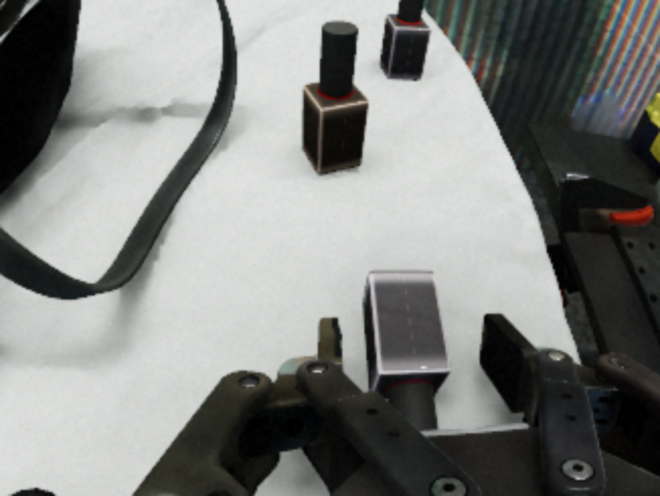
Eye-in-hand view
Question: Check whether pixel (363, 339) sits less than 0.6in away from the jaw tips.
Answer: Nope.

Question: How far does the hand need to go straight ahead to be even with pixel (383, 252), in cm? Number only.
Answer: 5.2

